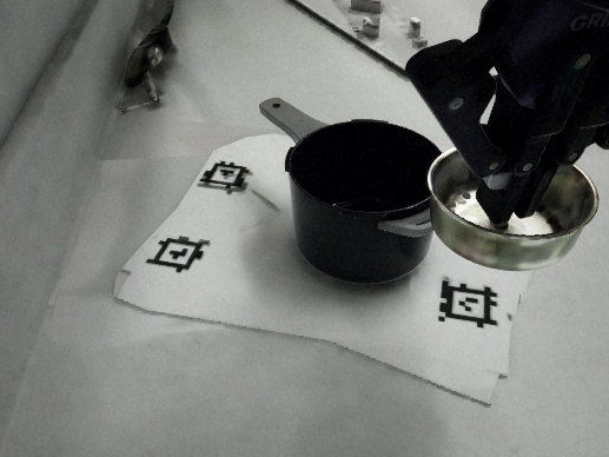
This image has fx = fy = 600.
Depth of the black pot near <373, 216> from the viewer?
~38.2 cm
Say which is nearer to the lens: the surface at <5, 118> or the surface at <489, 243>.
The surface at <489, 243>
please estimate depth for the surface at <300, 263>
~46.1 cm
